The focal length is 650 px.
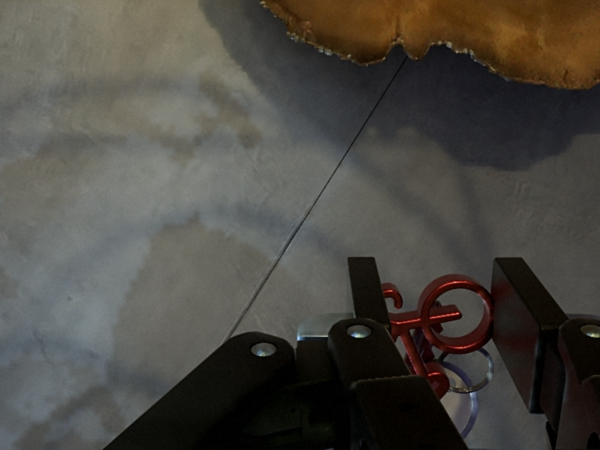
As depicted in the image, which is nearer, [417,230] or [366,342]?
[366,342]

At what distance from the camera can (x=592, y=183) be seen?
279 millimetres

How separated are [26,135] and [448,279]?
0.593 ft

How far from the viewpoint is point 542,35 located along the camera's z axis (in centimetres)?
22.4

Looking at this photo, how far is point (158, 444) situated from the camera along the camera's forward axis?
0.303ft

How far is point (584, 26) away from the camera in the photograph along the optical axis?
22.3 cm

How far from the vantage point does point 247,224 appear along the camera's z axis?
269 mm

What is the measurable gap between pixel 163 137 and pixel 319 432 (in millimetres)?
170

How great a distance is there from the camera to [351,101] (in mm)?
266

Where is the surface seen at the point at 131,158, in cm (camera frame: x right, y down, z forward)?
(-6.9, -2.7, 26.2)

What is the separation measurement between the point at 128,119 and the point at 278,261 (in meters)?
0.084

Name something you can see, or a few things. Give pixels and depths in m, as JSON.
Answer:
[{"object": "red bicycle keychain", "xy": [417, 319], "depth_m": 0.165}]

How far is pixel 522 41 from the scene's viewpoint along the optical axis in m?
0.222

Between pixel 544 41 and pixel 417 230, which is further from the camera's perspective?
pixel 417 230

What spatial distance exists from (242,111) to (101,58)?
0.060 metres

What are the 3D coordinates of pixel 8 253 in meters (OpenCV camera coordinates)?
(-0.119, 0.012, 0.263)

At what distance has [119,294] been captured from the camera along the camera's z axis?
269 millimetres

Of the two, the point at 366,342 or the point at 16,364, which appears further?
the point at 16,364
